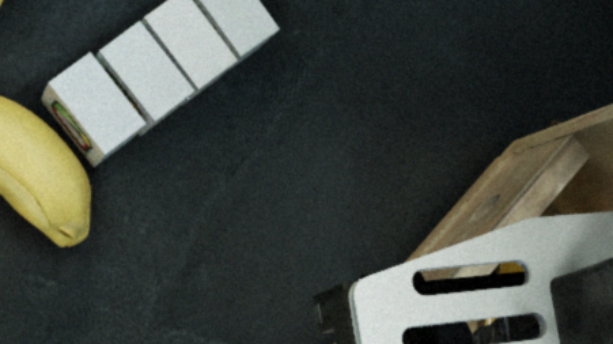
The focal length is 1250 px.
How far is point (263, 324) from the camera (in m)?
0.529
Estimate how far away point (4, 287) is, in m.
0.503
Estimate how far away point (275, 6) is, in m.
0.547
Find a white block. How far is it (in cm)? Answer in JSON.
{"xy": [91, 99], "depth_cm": 48.3}
